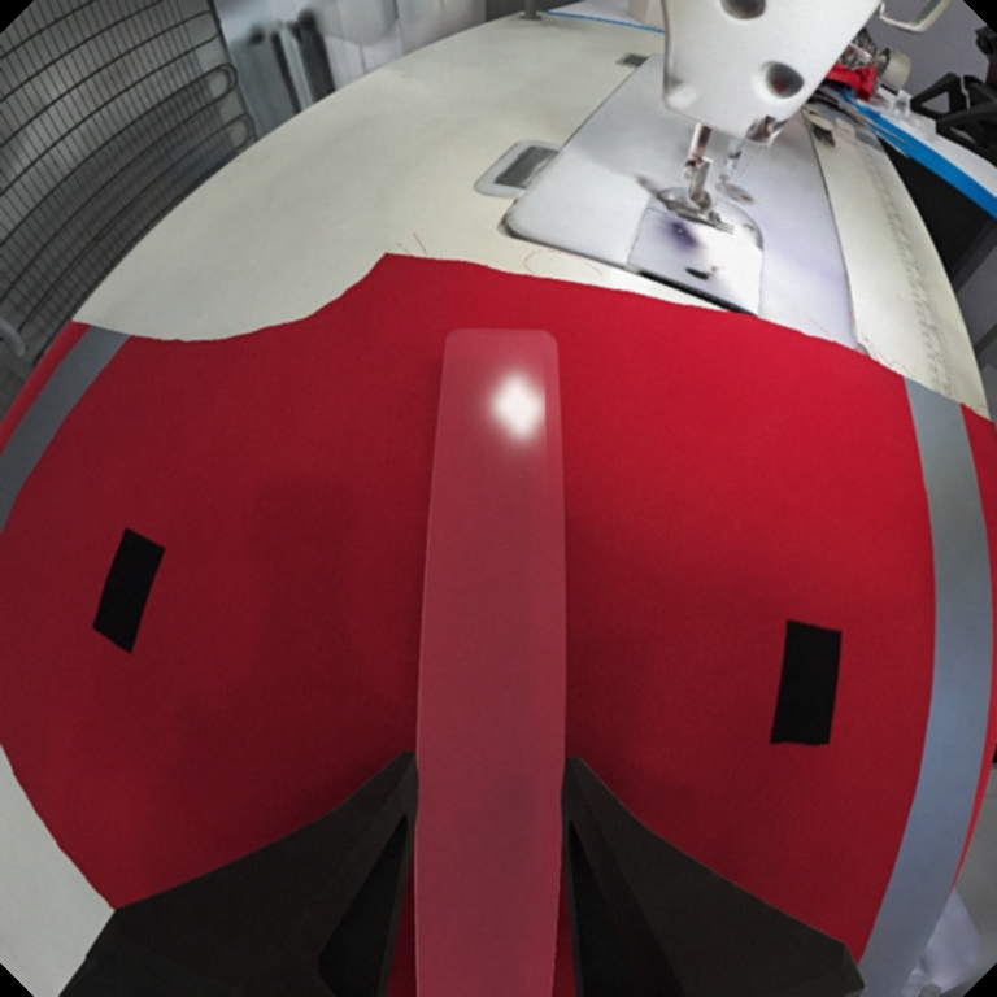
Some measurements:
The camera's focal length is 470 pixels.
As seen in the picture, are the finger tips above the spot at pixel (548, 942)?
yes
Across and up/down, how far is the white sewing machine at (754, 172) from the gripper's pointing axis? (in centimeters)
17.0 right, 24.9 up
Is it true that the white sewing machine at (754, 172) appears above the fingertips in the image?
yes
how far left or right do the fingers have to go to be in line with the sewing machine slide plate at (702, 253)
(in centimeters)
9.6 right
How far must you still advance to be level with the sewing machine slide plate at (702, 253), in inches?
5.1
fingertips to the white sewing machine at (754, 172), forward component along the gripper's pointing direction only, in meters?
0.192
